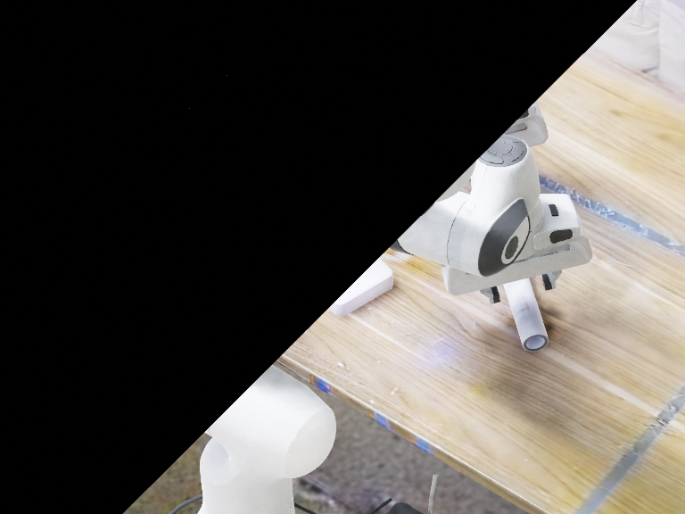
distance from camera to the surface at (x=331, y=460):
469 centimetres
the surface at (x=498, y=341) observed depth:
372 centimetres
sensor-to-surface at (x=402, y=509) distance:
455 centimetres
the surface at (x=334, y=403) vs the surface at (x=649, y=188) depth delta:
87 centimetres
the surface at (x=563, y=86) range from camera:
404 centimetres
depth to the surface at (x=503, y=460):
359 centimetres
range the surface at (x=334, y=403) to the surface at (x=503, y=460):
120 centimetres
